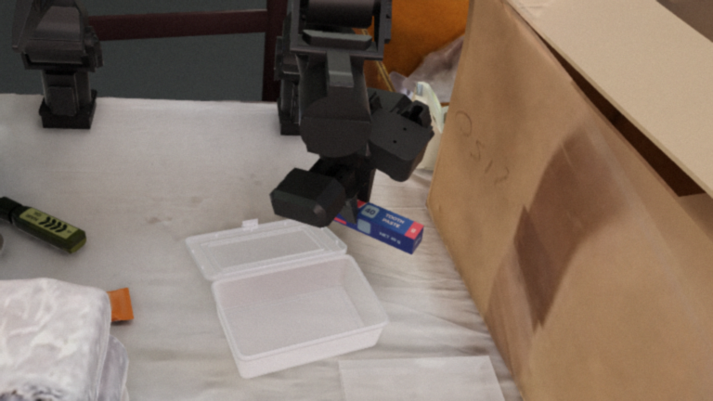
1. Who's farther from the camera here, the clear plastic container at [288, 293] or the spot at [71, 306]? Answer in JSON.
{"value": "clear plastic container at [288, 293]"}
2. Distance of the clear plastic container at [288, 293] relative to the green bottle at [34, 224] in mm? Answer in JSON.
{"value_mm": 282}
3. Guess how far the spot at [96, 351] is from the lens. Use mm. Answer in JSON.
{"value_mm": 495}
